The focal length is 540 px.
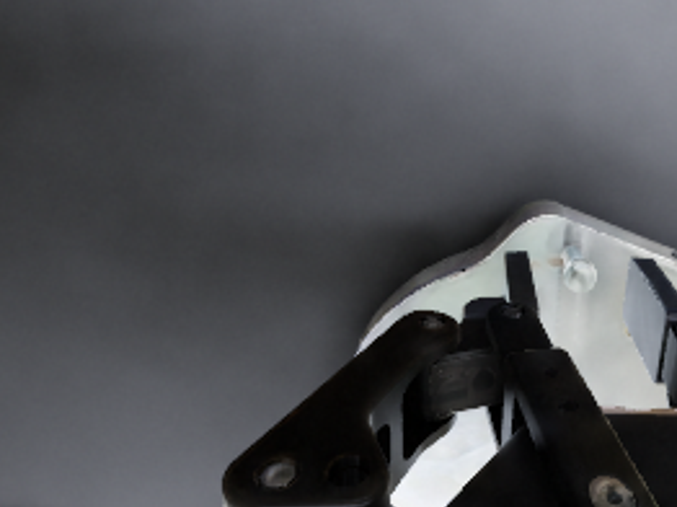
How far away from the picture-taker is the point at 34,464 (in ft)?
1.073

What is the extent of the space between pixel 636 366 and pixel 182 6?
0.225 m

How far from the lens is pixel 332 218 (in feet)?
0.773

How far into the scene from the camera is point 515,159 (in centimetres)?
20.5

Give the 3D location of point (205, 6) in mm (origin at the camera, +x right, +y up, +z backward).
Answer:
(-43, 91, -216)

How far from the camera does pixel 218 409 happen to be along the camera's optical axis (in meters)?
0.289

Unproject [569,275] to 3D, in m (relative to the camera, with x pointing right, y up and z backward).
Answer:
(0.081, -0.007, -0.174)

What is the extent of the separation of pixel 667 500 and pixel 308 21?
0.192 metres

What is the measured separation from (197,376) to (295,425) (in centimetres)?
19.8

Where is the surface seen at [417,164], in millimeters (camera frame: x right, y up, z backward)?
(35, 37, -217)

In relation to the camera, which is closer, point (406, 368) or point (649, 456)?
point (649, 456)

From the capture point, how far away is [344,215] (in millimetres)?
234

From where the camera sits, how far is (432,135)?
0.692 feet

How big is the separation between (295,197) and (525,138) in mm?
97

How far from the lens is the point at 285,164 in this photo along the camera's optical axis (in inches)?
9.13

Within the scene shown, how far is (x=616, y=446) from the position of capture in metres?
0.073

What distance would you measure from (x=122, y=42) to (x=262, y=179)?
69 mm

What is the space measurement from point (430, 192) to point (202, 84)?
0.096 meters

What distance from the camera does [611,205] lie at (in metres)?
0.201
